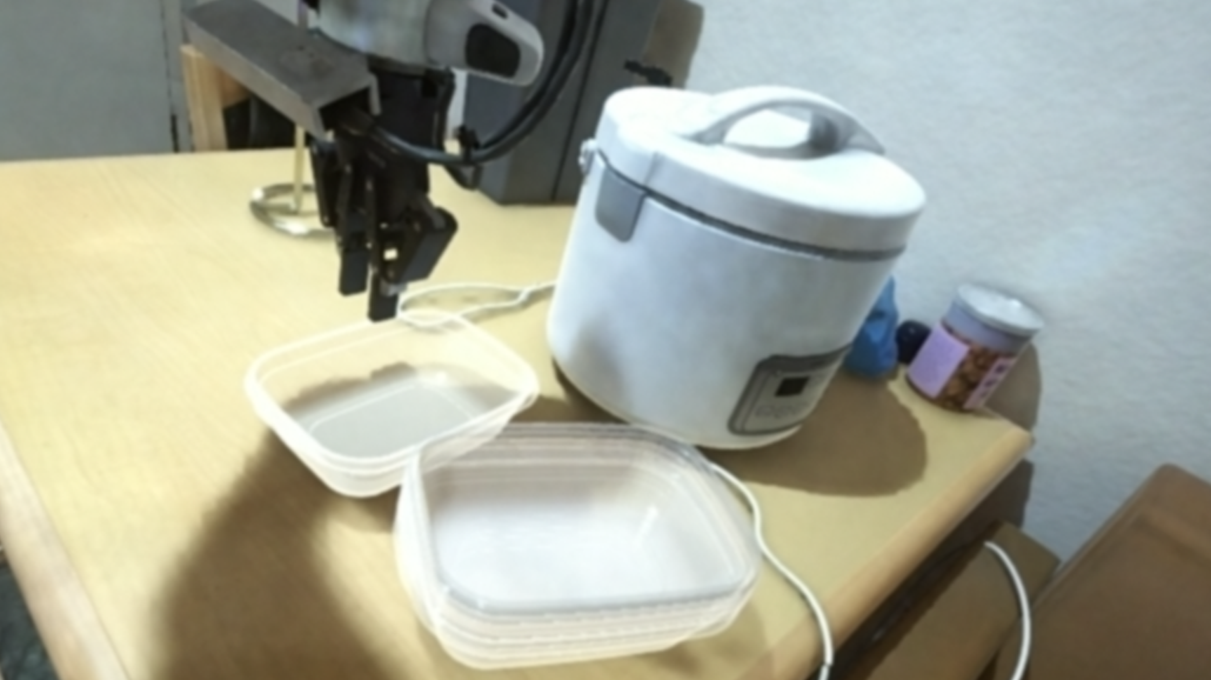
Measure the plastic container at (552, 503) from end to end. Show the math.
Actual size ≈ 21.0 cm
Opposite edges: (404, 521), (749, 521)
Size in pixels = 749 - 404 = 345 px
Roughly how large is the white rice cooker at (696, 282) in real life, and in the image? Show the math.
Actual size ≈ 28.4 cm
Opposite edges: (621, 419), (802, 90)
Size in pixels = √((802 - 621)² + (419 - 90)²) = 376 px
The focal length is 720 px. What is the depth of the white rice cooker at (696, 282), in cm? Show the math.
Depth = focal length × actual size / size in pixels = 720 × 28.4 / 376 = 54.4 cm
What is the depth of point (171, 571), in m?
0.426
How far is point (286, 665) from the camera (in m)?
0.396
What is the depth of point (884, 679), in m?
0.580
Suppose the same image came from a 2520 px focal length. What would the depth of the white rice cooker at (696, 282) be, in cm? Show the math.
Depth = focal length × actual size / size in pixels = 2520 × 28.4 / 376 = 190.3 cm
